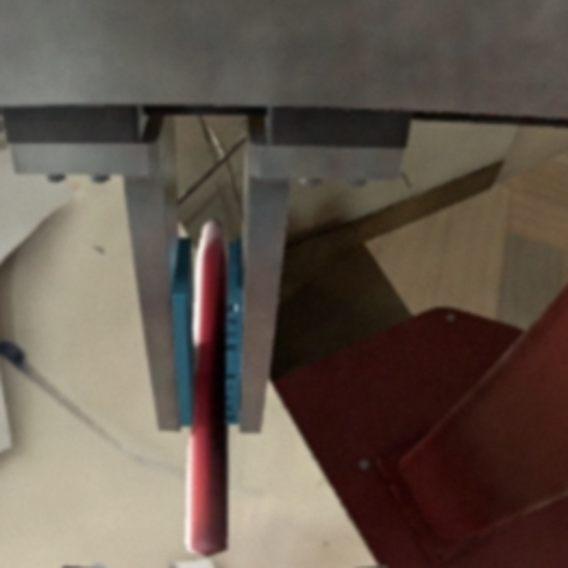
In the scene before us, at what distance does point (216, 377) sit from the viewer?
0.161 m

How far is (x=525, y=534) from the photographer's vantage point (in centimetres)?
78.7

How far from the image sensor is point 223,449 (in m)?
0.154

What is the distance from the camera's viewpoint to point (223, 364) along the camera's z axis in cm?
16.5

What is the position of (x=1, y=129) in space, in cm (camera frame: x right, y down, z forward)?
(-19.6, -10.4, 38.5)

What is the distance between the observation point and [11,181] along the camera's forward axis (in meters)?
0.373

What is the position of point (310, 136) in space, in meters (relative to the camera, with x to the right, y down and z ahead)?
(0.004, -0.024, 0.097)

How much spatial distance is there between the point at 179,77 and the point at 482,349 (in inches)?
36.09

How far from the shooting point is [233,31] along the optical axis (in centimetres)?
8.2

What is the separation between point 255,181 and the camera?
0.110 meters

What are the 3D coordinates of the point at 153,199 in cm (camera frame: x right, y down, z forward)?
(-2.4, -1.5, 11.1)

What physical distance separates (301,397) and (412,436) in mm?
169

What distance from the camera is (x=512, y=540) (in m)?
0.782

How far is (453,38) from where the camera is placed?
0.277 feet
